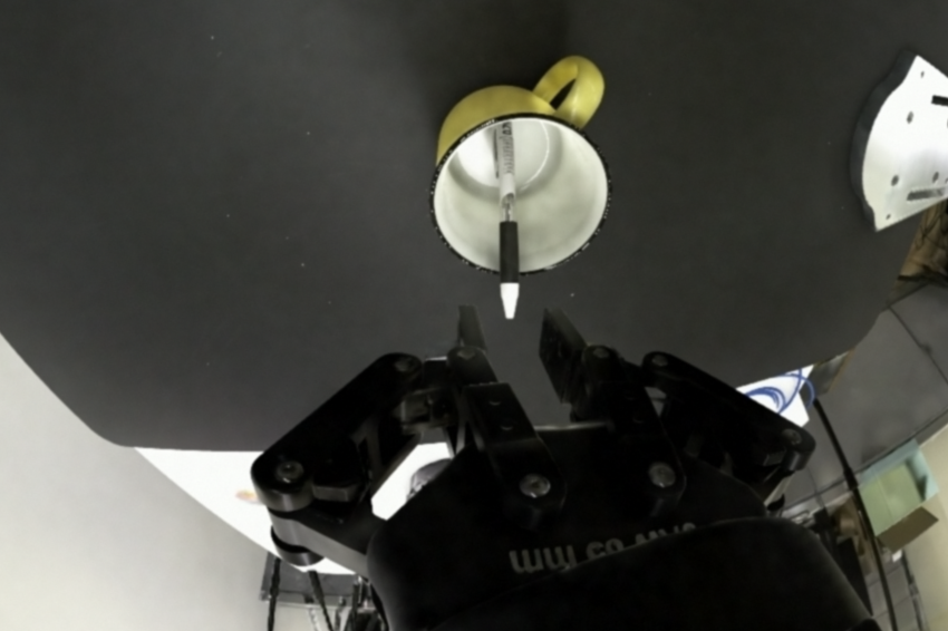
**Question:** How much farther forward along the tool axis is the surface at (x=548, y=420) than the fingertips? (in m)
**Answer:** 0.26 metres.

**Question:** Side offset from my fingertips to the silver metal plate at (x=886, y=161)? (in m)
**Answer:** Right: 0.40 metres.

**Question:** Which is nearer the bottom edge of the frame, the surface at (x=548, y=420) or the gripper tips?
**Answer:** The surface at (x=548, y=420).

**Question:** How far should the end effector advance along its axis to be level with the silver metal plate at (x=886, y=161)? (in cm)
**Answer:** 11 centimetres.

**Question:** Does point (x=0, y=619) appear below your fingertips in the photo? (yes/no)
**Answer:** Yes.

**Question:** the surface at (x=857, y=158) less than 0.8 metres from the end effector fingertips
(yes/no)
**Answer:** Yes.

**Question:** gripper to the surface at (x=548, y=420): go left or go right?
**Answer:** Right.

